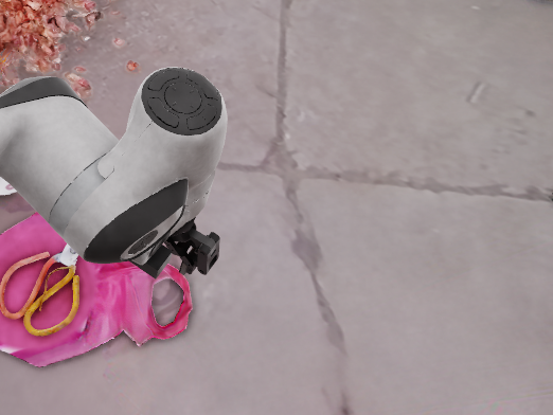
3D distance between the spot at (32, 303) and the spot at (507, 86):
79 cm.
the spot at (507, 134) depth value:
155 cm.
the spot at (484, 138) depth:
154 cm.
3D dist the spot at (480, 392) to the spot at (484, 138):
39 cm.
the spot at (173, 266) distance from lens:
137 cm.
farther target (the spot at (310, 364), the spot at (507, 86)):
The spot at (507, 86).
